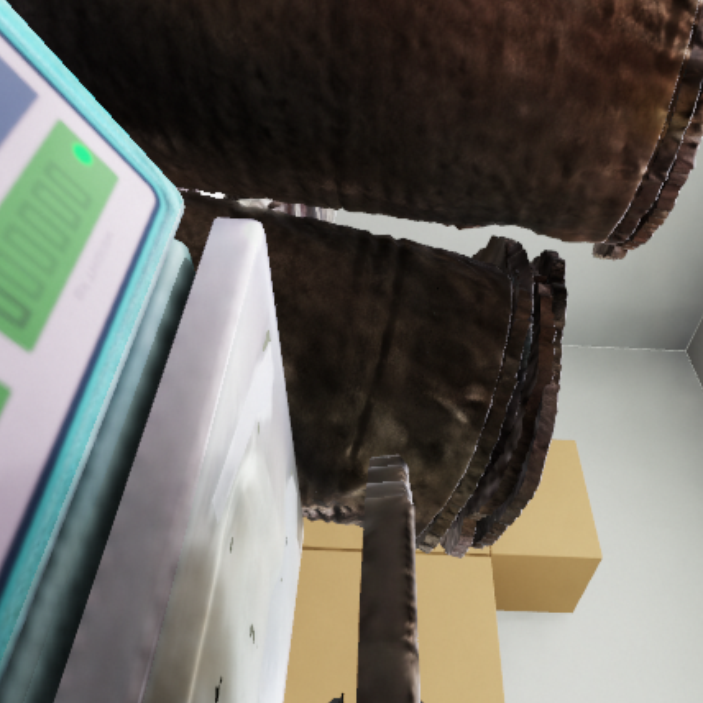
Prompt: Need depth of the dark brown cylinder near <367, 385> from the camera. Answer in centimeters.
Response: Roughly 34.2 centimeters.

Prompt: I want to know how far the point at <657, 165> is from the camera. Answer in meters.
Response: Roughly 0.308 meters.

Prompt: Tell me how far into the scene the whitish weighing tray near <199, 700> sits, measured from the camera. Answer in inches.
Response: Roughly 7.0 inches.

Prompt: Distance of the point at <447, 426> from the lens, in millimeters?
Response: Roughly 343 millimeters.

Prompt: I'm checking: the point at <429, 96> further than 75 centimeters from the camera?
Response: No.

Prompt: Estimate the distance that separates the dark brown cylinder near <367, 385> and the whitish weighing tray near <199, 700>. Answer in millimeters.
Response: Roughly 190 millimeters.

